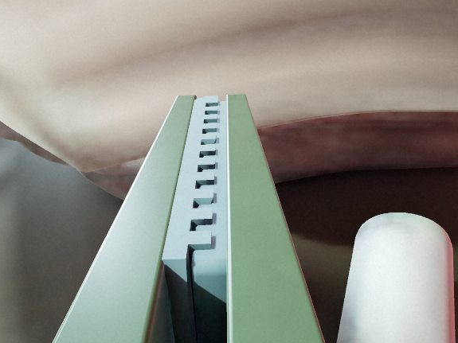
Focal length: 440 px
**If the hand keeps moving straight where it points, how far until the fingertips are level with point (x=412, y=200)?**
Point (x=412, y=200) is 17.9 cm ahead.

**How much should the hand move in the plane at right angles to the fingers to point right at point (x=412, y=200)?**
Shift 12.6 cm right and 11.5 cm down.

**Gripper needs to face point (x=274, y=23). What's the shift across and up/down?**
Move 1.7 cm right and 1.5 cm up.

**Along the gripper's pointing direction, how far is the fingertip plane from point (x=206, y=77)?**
Point (x=206, y=77): 7.3 cm.

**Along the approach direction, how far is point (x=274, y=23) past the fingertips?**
Close to 6.7 cm.

